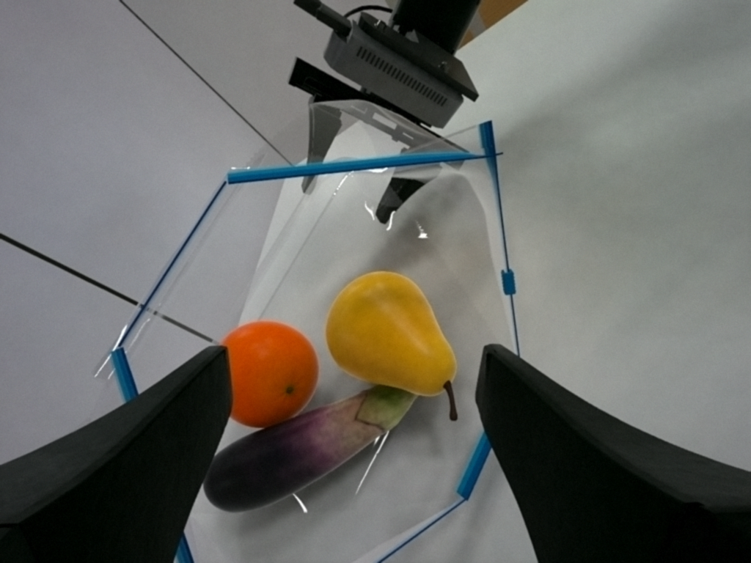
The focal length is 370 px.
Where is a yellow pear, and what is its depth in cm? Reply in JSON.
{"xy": [366, 327], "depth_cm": 21.1}
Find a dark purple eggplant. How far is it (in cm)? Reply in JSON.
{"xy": [227, 486], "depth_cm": 23.8}
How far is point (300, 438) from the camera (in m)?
0.232
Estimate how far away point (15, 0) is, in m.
0.405
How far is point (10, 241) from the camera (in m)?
0.324
